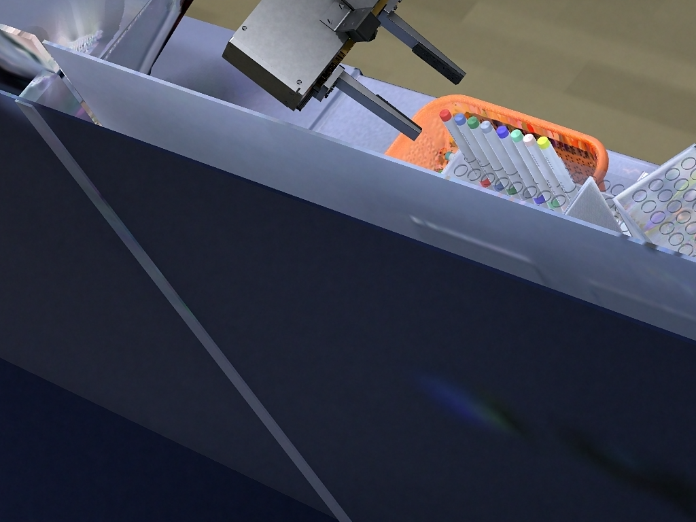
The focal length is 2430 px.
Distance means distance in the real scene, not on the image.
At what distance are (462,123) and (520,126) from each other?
37.3 cm

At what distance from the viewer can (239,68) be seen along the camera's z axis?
2.200 metres

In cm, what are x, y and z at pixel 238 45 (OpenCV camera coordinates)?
(-9.8, -19.2, 216.5)

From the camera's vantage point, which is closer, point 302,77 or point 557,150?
point 302,77

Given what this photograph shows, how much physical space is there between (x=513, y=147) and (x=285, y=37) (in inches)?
8.92

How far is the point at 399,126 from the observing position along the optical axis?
220.2 cm

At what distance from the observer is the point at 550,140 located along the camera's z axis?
254.7 cm

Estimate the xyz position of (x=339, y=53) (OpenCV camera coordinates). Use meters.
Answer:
(-0.008, -0.188, 2.201)

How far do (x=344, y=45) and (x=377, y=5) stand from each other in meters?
0.050

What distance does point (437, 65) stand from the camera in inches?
87.47

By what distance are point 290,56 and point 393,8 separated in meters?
0.111

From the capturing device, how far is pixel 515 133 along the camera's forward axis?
215.8cm

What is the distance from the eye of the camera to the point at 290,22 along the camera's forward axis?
2180 millimetres

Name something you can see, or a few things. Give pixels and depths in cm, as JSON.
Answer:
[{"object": "yellow-capped white marker", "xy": [550, 158], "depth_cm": 214.7}]

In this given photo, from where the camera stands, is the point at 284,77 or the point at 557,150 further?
the point at 557,150

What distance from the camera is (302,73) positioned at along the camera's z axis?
217.0 centimetres

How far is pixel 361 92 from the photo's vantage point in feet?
7.177
